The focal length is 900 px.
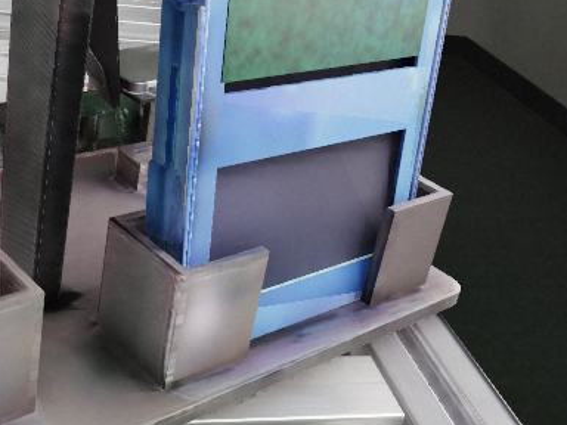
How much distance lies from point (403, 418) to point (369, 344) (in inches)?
1.46

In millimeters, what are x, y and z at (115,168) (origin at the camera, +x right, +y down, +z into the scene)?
(-73, -19, 387)

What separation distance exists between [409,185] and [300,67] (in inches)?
3.23

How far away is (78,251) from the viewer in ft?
1.078

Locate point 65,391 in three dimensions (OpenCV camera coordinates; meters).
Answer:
(-0.064, 0.052, 0.261)

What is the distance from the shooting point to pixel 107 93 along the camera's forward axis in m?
0.360

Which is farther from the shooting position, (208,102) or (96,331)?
(96,331)

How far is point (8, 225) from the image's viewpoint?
0.965 ft

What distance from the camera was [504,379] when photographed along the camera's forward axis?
1.790 meters

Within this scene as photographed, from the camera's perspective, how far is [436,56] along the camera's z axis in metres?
0.314

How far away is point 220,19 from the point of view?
0.794 ft

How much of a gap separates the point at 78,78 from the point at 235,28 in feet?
0.165

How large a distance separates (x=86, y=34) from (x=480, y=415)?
6.86 inches

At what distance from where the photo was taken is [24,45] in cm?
26.2

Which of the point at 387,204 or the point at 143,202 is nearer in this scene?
the point at 387,204

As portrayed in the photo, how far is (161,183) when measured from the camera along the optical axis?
262 millimetres

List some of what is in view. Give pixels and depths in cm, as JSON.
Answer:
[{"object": "grey parts holder tray", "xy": [92, 303], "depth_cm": 30.2}, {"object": "hard drive", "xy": [328, 109], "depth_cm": 28.6}]

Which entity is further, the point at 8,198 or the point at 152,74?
the point at 152,74
